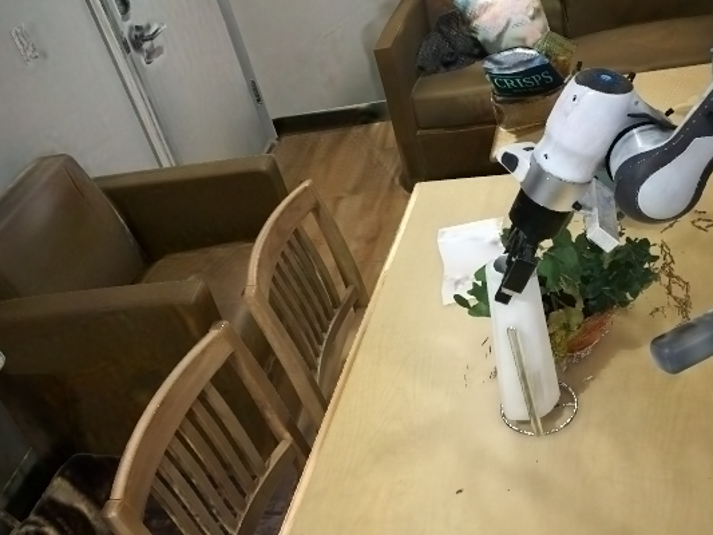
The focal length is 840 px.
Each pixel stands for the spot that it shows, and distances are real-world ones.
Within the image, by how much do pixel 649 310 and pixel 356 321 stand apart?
870mm

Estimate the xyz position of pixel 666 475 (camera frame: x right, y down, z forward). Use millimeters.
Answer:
(456, 305, 1227)

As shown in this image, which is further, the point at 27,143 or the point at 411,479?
the point at 27,143

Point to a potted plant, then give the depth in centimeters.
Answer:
(593,296), 132.1 centimeters

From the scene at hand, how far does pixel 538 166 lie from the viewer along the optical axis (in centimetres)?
109.0

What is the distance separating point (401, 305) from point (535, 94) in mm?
1413

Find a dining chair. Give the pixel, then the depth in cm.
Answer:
[126, 491], 135.8 cm

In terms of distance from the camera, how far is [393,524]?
4.212 ft

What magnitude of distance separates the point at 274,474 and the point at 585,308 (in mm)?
756

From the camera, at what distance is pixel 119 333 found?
2227 millimetres

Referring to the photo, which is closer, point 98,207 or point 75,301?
point 75,301

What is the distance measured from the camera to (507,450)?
52.92 inches

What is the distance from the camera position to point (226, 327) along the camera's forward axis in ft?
5.438

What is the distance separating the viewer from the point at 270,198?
2703 mm

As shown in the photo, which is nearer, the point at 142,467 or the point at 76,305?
the point at 142,467

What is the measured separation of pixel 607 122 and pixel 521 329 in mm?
351

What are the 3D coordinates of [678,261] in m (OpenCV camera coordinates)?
(0.622, -0.012, 1.611)

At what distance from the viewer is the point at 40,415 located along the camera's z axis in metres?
2.485

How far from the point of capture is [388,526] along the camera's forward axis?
50.57 inches
